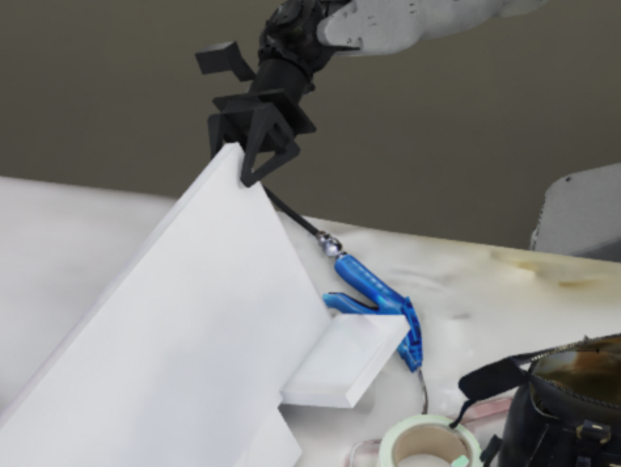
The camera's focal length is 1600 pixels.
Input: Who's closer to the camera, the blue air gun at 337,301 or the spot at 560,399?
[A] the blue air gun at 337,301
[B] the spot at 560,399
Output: [B]
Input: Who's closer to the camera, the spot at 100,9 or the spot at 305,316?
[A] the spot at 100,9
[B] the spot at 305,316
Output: [B]
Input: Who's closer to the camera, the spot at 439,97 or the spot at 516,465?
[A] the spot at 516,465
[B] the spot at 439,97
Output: [A]
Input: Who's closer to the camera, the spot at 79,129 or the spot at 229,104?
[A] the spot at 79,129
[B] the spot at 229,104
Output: [B]
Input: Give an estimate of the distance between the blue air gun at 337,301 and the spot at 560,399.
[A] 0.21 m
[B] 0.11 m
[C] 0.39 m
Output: [C]
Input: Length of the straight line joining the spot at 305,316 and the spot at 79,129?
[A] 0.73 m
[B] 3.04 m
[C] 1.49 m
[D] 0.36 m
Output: [C]
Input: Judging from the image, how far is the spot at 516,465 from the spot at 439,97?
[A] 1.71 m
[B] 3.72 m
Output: [A]
